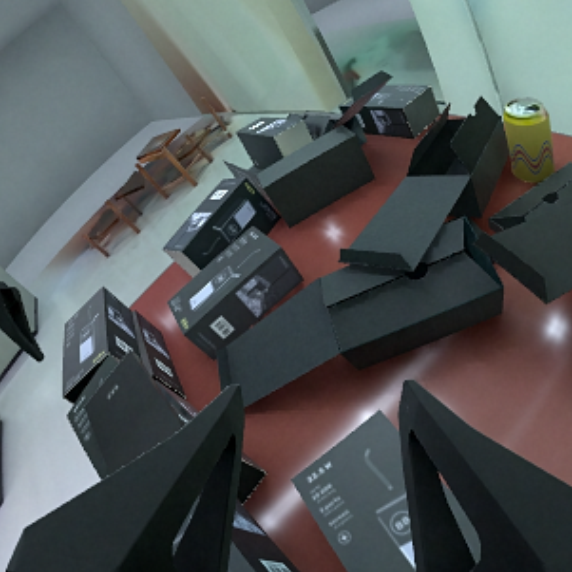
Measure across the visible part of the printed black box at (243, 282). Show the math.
Actual size ≈ 17.7 cm
Edges: (184, 336), (281, 248)
Apparent size = sqrt((281 - 184)^2 + (336 - 248)^2) = 131 px
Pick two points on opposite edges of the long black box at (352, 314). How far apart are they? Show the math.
Actual size ≈ 10.9 cm
Edges: (334, 272), (373, 364)
Apparent size = sqrt((373 - 334)^2 + (364 - 272)^2) = 100 px
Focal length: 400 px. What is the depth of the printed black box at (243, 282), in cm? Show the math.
Distance = focal length * actual size / apparent size = 400 * 17.7 / 131 = 54.0 cm
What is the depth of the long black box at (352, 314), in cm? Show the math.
Distance = focal length * actual size / apparent size = 400 * 10.9 / 100 = 43.6 cm
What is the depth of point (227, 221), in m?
0.640
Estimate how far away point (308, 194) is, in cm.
64.2
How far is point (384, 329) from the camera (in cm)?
38.1
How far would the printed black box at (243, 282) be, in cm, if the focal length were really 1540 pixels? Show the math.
Distance = focal length * actual size / apparent size = 1540 * 17.7 / 131 = 208.1 cm
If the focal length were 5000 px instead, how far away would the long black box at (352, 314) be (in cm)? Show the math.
Distance = focal length * actual size / apparent size = 5000 * 10.9 / 100 = 545.0 cm
